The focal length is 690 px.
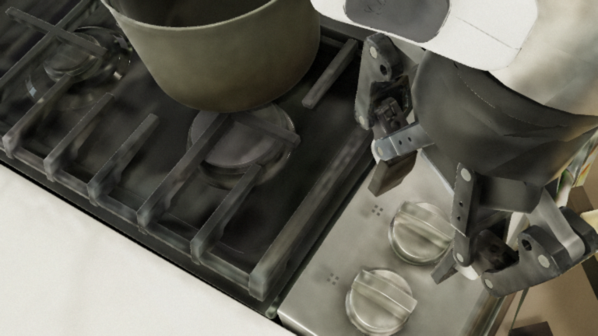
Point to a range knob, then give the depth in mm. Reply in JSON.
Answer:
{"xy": [384, 289], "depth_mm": 510}

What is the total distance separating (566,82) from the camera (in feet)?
0.68

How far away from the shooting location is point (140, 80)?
2.428 feet

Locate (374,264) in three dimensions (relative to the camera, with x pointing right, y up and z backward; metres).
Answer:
(0.062, -0.079, -0.562)

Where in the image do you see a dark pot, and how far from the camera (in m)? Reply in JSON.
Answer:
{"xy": [202, 66], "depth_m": 0.552}

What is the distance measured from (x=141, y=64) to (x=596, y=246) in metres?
0.57

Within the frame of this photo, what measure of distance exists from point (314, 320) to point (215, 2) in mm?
334

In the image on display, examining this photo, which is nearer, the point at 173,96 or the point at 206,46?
the point at 206,46

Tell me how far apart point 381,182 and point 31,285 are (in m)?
0.36

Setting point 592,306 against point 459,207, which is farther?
point 592,306

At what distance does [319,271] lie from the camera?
1.823 ft

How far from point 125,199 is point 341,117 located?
0.22m

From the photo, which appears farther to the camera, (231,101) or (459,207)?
(231,101)

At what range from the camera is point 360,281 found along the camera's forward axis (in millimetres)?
515

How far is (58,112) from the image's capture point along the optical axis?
73.1 centimetres

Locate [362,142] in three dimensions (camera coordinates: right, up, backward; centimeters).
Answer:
(5.5, 2.2, -59.1)

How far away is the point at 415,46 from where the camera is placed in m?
0.33

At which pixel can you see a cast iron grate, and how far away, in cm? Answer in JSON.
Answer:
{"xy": [191, 159], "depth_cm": 60.7}

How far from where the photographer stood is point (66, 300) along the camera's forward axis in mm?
582

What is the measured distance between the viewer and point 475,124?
0.828 ft
